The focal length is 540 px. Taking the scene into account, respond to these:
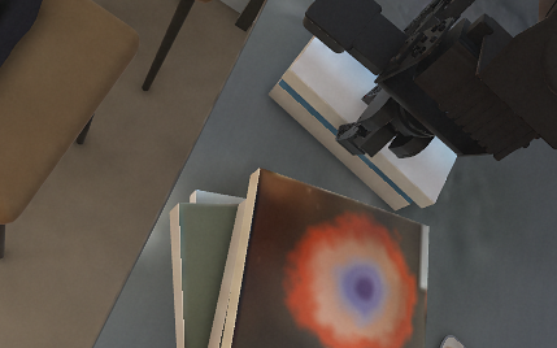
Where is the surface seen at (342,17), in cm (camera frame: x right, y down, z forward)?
(4.8, -11.8, 41.4)

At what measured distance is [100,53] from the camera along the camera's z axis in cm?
87.1

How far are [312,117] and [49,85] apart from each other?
0.432 metres

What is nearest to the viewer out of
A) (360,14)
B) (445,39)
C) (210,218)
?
(445,39)

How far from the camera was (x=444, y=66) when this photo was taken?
0.352 metres

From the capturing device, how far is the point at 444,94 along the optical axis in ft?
1.195

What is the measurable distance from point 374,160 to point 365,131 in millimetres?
95

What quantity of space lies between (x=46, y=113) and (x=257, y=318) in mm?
567

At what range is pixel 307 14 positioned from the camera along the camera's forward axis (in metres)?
0.412

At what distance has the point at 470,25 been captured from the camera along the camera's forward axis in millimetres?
357

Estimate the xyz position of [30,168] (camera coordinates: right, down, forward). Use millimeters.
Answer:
(-357, -8, 762)

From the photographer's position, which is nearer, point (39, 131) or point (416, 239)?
point (416, 239)

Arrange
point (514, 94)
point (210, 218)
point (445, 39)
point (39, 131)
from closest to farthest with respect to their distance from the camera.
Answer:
point (514, 94)
point (445, 39)
point (210, 218)
point (39, 131)

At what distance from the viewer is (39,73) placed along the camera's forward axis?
0.815 m

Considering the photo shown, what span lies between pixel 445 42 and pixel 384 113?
101mm

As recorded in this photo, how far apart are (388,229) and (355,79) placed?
0.234 meters

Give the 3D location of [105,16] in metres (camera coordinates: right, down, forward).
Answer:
(-0.287, -0.262, 0.899)

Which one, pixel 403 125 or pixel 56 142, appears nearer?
pixel 403 125

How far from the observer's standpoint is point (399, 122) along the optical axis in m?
0.452

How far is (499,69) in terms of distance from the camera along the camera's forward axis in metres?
0.292

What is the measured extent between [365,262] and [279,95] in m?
0.270

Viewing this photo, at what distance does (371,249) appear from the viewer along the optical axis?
44.8 centimetres

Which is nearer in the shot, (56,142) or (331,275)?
(331,275)
